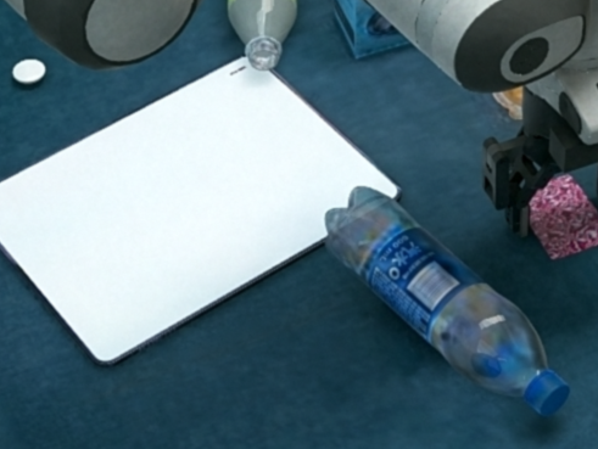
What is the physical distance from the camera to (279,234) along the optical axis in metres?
1.687

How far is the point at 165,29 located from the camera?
3.719 feet

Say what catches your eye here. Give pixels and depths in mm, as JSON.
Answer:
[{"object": "white disc", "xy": [32, 67], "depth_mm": 1825}, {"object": "clear bottle", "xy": [474, 330], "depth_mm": 1539}, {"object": "white board", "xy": [141, 189], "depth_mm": 1728}]

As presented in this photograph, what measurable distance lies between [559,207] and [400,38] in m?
0.237

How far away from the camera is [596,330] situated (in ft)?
5.286

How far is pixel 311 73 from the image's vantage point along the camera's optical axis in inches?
71.70

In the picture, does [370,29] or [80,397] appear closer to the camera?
[80,397]

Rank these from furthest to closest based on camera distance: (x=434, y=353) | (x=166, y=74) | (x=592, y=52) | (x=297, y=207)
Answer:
(x=166, y=74)
(x=297, y=207)
(x=434, y=353)
(x=592, y=52)

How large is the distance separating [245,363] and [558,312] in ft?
0.816

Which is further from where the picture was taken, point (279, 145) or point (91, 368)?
point (279, 145)

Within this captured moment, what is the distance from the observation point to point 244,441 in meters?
1.555

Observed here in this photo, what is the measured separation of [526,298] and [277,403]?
0.219 m

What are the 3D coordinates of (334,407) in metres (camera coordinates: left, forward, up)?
(-0.027, 1.572, -0.139)

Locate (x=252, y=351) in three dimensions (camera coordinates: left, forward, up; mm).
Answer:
(36, 1613, -99)

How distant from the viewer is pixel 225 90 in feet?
5.917

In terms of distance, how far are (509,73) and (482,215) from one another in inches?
10.90

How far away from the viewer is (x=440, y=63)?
4.770 ft

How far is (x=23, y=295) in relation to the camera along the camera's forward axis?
1.662 meters
